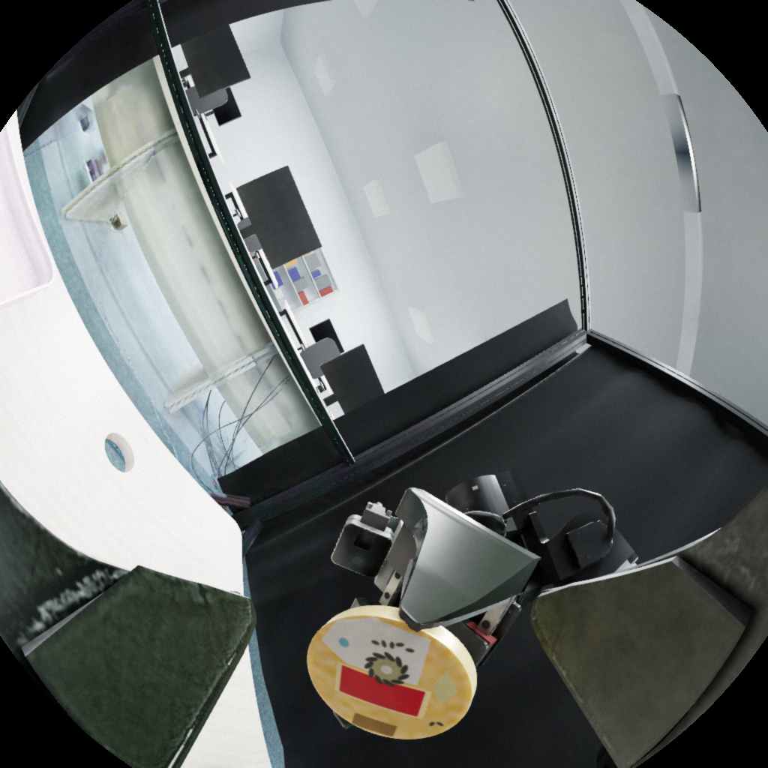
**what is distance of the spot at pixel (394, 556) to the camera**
20.2 centimetres.

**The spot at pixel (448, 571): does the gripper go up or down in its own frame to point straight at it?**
Down.

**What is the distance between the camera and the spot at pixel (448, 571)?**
11.9 centimetres.

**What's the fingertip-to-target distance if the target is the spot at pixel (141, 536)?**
31.4 centimetres.

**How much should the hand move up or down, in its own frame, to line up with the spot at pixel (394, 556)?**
Down: 6.5 centimetres.

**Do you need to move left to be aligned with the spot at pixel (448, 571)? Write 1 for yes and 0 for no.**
0

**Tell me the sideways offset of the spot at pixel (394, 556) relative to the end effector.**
Right: 0.5 centimetres.

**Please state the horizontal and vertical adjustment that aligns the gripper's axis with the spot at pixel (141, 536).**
Left: 25.4 centimetres, down: 10.2 centimetres.

